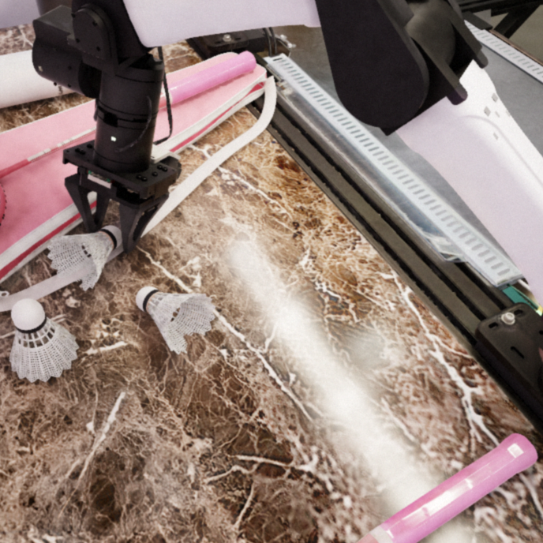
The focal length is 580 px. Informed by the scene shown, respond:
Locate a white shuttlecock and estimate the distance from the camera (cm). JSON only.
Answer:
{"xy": [110, 241], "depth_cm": 63.1}

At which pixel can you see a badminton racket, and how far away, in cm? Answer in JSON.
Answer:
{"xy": [389, 535], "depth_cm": 44.4}

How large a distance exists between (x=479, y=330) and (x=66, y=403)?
400 mm

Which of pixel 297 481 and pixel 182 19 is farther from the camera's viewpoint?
pixel 297 481

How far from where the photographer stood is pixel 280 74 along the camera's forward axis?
0.916 metres

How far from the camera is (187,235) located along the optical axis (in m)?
0.676

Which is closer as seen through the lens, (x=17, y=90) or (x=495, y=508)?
(x=495, y=508)

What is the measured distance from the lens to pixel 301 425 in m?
0.528

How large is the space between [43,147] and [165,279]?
0.811ft

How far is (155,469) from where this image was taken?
0.493m

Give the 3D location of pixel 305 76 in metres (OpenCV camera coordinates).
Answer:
(0.053, -0.308, 0.917)

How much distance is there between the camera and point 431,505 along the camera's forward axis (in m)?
0.460

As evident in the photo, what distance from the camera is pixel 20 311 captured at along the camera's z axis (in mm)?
499

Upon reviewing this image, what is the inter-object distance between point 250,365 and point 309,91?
0.495m

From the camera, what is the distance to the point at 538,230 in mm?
421

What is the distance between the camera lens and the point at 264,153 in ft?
2.580

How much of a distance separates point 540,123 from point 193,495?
2.399 feet

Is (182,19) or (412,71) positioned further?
(182,19)

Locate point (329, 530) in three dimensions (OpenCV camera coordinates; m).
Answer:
(0.047, 0.209, 0.469)
